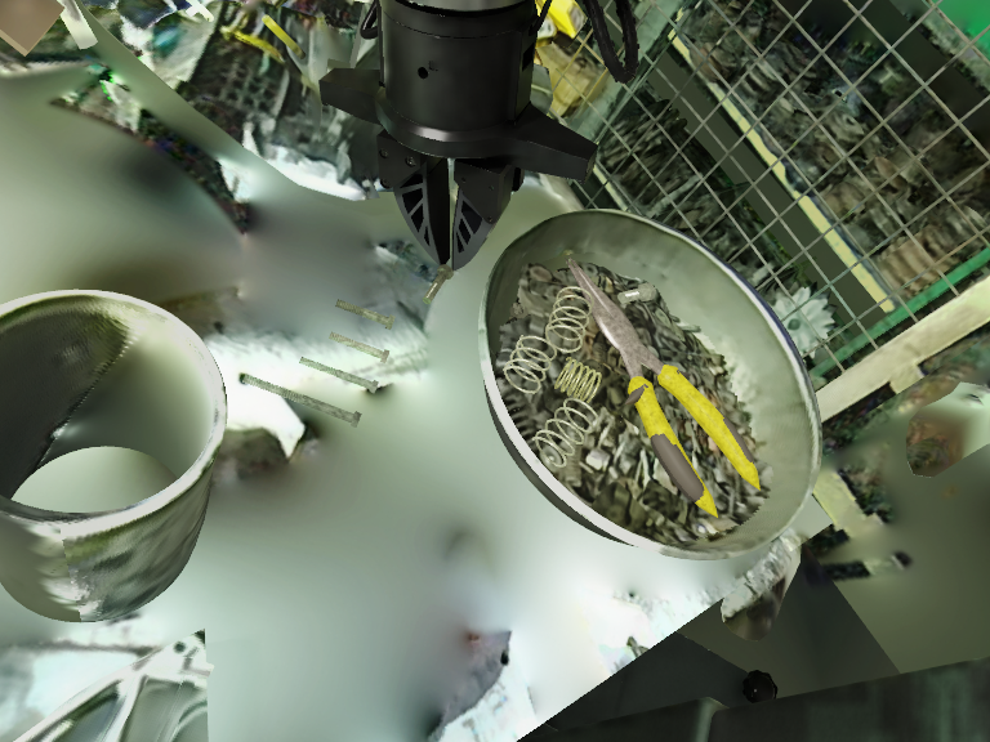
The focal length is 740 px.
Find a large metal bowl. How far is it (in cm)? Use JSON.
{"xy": [747, 327], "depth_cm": 55.1}
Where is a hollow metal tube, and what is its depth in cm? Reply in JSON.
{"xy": [117, 381], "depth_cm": 31.3}
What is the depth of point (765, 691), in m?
1.337
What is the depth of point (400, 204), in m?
0.419
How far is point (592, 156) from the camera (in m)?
0.360
